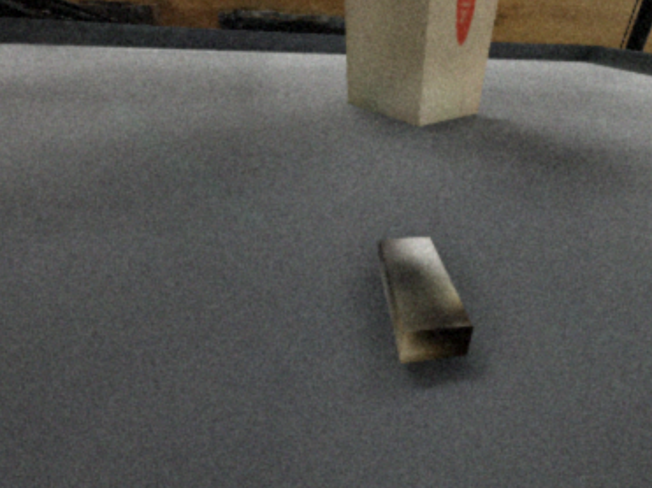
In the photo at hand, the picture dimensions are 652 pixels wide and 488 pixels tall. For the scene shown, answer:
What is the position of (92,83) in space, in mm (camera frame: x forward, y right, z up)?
(302, -156, 112)

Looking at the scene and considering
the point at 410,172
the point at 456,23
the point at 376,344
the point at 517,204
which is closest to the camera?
the point at 376,344

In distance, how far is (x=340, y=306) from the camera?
0.273 feet

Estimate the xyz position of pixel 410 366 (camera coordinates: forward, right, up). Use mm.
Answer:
(67, 18, -24)

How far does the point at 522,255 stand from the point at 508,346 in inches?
1.49

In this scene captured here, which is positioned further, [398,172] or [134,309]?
[398,172]

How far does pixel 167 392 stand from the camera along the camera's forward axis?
6.9cm

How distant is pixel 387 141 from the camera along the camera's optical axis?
18.5 centimetres

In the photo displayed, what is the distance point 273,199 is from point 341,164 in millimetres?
42

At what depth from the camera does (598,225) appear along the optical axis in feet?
0.34

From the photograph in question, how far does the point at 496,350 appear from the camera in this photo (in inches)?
2.63

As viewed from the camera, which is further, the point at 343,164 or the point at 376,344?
the point at 343,164

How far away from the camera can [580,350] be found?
0.209ft

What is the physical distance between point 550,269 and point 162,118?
21.3 cm

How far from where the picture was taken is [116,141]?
0.19 metres

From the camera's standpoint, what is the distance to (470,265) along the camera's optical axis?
0.09 meters

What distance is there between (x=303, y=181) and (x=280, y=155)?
3.2cm
